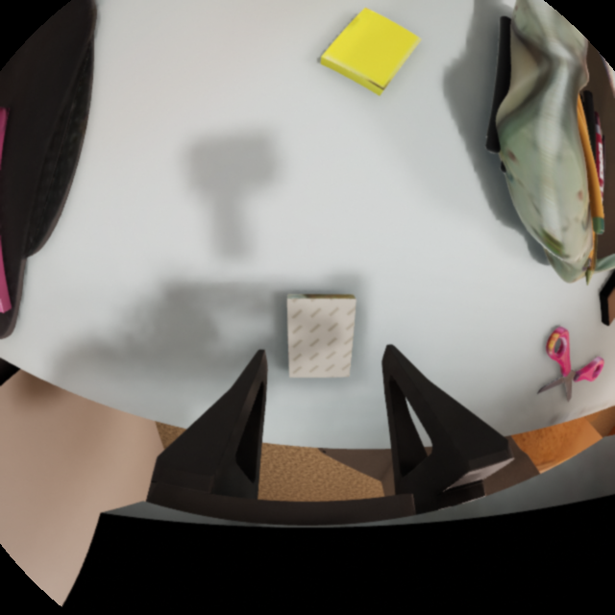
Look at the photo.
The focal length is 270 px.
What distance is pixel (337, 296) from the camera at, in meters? Seen from the camera, pixel (337, 296) lies at a depth of 0.141 m.
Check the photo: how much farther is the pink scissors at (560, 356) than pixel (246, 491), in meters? The camera's distance to the pink scissors at (560, 356) is greater than its distance to pixel (246, 491) by 0.073 m.
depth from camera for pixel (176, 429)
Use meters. The distance from the camera to pixel (176, 429) comes out to 1.204 m.
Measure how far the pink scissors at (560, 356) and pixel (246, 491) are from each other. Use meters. From the pink scissors at (560, 356) to pixel (246, 491) it is 0.257 m.
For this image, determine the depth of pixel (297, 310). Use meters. The depth of pixel (297, 310) is 0.140 m.
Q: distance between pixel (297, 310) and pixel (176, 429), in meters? From pixel (297, 310) to pixel (176, 429) it is 1.425 m.
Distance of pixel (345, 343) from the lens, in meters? Looking through the camera, pixel (345, 343) is about 0.147 m away.
